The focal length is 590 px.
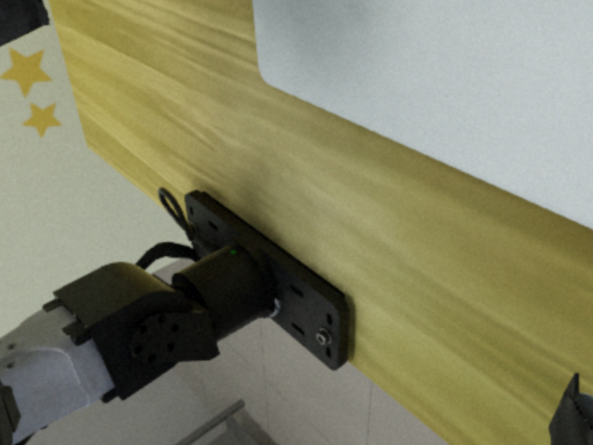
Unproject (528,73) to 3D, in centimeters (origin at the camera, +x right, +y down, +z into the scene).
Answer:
(9.2, -5.9, 22.7)

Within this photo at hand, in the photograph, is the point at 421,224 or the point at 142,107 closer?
the point at 421,224

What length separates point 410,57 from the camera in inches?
10.64

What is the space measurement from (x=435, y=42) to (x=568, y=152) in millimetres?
74

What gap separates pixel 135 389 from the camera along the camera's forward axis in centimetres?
39.9

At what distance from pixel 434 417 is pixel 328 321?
0.10m

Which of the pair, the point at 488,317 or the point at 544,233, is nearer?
the point at 544,233

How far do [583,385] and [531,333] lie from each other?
3.4 cm

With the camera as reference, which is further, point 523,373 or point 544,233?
point 523,373

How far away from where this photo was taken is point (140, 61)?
0.53 metres

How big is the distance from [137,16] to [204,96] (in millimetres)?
102

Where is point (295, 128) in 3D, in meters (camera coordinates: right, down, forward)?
(-0.001, -0.062, 0.386)

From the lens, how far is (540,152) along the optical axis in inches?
9.40

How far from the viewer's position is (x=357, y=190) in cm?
36.2

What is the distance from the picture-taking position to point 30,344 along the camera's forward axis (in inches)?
14.61

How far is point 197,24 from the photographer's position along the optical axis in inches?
16.79

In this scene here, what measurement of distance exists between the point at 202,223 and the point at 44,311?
16.1 centimetres

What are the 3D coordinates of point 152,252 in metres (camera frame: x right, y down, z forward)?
(-0.129, 0.027, 0.538)

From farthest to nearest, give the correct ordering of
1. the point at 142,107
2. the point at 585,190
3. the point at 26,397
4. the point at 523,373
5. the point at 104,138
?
the point at 104,138, the point at 142,107, the point at 26,397, the point at 523,373, the point at 585,190

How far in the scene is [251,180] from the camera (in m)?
0.46

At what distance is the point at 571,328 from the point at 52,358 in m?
0.29

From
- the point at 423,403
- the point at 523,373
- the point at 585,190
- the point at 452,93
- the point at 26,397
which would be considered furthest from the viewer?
the point at 423,403

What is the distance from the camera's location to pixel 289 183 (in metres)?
0.42
